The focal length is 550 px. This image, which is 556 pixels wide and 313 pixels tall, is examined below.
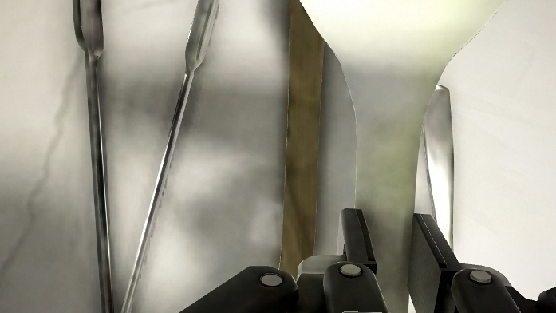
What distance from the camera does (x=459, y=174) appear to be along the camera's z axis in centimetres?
35.5

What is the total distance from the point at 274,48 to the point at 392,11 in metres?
0.178

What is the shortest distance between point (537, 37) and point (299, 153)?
17.9 centimetres

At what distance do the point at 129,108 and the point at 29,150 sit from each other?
65 mm

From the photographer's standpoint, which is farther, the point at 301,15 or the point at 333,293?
the point at 301,15

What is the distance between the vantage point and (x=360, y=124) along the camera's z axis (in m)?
0.173

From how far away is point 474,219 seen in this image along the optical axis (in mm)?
354

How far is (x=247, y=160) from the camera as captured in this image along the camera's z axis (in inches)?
13.84

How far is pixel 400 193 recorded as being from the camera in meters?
0.165

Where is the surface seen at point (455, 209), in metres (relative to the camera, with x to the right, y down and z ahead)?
(0.117, 0.035, 0.354)

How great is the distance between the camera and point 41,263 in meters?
0.345

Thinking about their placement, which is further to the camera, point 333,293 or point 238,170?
point 238,170

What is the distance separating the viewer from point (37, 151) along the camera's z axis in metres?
0.348

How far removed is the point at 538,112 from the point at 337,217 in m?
0.152

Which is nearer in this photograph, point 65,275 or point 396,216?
point 396,216

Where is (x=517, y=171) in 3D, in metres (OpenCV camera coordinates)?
(0.160, 0.010, 0.356)

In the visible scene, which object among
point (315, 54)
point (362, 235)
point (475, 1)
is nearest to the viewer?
point (362, 235)

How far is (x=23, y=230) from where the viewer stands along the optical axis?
0.346 meters

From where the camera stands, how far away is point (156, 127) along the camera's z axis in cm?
35.1

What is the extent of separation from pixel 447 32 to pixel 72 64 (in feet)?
0.828

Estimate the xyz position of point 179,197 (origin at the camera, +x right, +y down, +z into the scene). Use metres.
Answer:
(-0.061, 0.026, 0.349)

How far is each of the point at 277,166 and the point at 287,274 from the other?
23.2cm

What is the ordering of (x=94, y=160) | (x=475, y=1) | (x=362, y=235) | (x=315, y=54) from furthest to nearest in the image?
(x=315, y=54) → (x=94, y=160) → (x=475, y=1) → (x=362, y=235)
